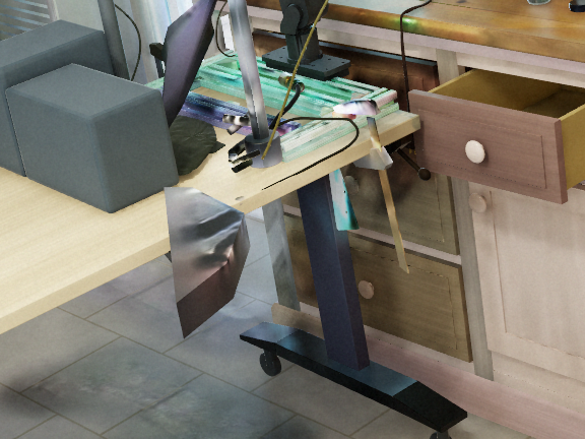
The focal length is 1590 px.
the depth at the grey box at (108, 120), in m? Format: JSON
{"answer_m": 2.64}

I need to know which is nearer the camera, the surface at (118, 62) or the angular sheet at (199, 255). Format: JSON
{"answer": "angular sheet at (199, 255)"}

Find the distance between the surface at (351, 250) and the camera. Use m. Format: JSON
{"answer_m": 3.43}

Checking: how far is the surface at (467, 252) from my camera right now, in m? Format: JSON
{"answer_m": 3.18}

